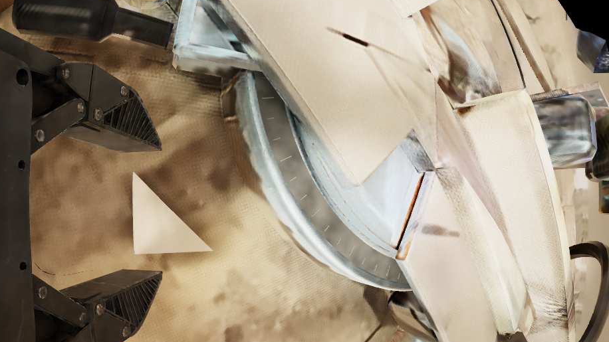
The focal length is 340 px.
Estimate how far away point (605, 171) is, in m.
0.214
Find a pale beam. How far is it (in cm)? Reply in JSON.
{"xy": [506, 301], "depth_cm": 24.3}
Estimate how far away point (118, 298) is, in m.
0.136
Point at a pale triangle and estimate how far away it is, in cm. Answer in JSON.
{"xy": [173, 233], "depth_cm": 20.6}
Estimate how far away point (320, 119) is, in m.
0.183
